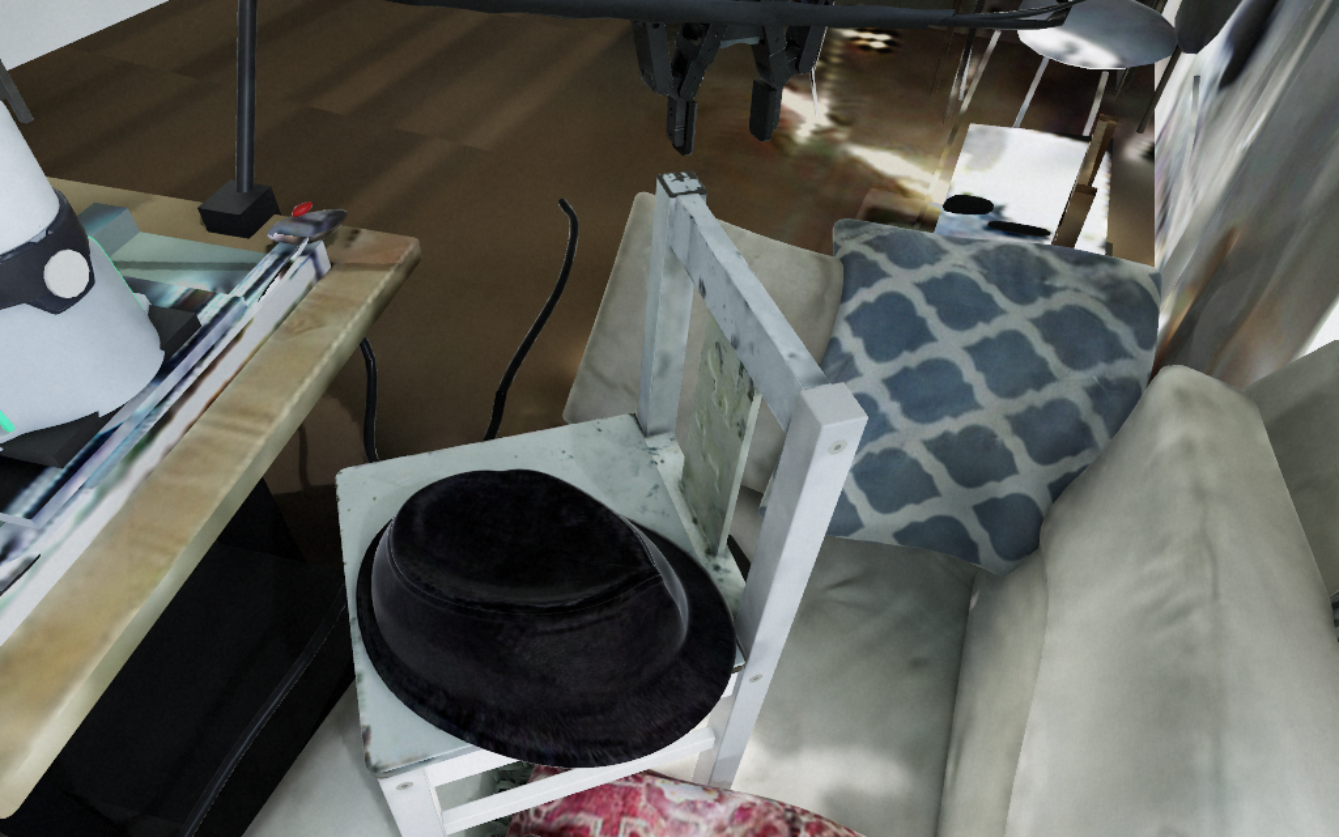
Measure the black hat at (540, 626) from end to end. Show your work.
True span ≈ 25.4 cm
Endpoints: (376, 534), (704, 717)
Span in pixels = √((704 - 376)² + (717 - 534)²) = 376 px
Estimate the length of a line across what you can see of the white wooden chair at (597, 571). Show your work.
True span ≈ 37.9 cm
Endpoints: (376, 778), (818, 366)
Span in pixels = √((818 - 376)² + (778 - 366)²) = 604 px
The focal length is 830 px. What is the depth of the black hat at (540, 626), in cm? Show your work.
Distance from the camera = focal length × true span / span in pixels = 830 × 25.4 / 376 = 56.1 cm
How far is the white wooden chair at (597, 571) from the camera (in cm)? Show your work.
Distance from the camera = focal length × true span / span in pixels = 830 × 37.9 / 604 = 52.1 cm
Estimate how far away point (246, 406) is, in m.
0.72
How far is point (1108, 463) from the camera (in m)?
0.83
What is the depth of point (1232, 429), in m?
0.73
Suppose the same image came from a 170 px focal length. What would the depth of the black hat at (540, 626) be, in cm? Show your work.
Distance from the camera = focal length × true span / span in pixels = 170 × 25.4 / 376 = 11.5 cm
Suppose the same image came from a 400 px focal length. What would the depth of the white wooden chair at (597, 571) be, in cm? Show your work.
Distance from the camera = focal length × true span / span in pixels = 400 × 37.9 / 604 = 25.1 cm
